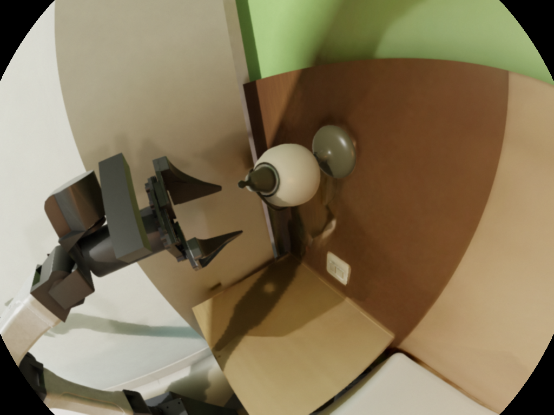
The estimated depth of the white wall lamp shade at (292, 166) from the camera is 305 millimetres.
The real-world distance between the wall switch plate at (329, 256) and the white wall lamp shade at (292, 166) is approximately 338 millimetres.
Looking at the wall lamp mount at (337, 153) and the wall switch plate at (329, 256), the one further back is the wall switch plate.
The depth of the point at (60, 290) is 123 millimetres.
From where the picture was taken, the point at (197, 265) is about 223 millimetres away.
